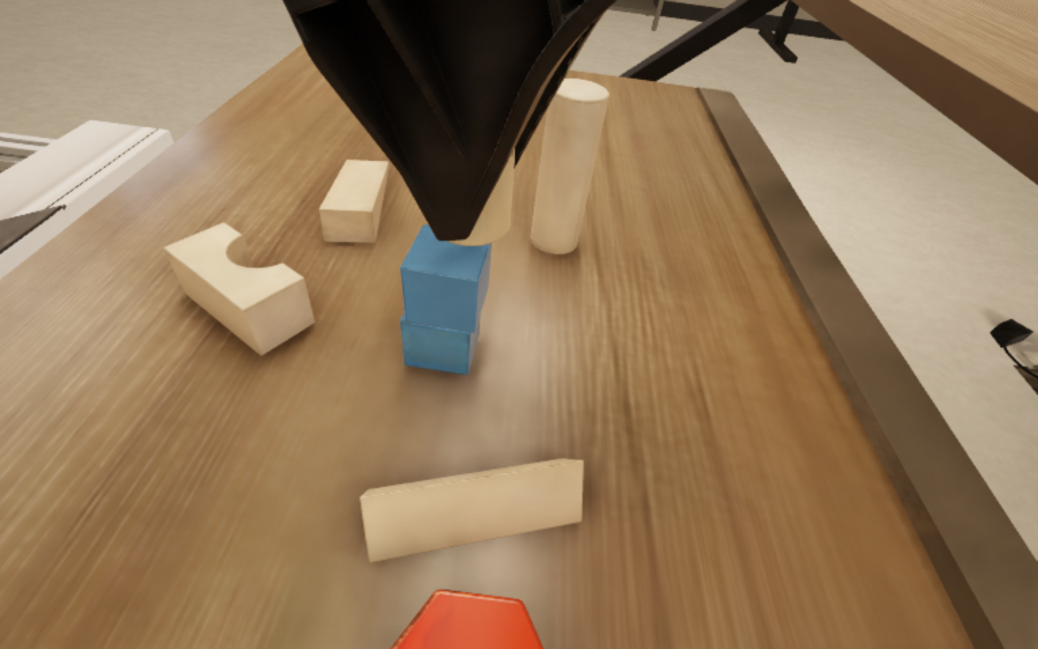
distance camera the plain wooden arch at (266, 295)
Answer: ~8.3 in
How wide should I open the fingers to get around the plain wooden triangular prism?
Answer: ~0.9 in
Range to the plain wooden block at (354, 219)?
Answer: ~11.0 in
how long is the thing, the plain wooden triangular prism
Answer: ~3.0 in
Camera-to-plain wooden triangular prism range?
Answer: ~6.7 in
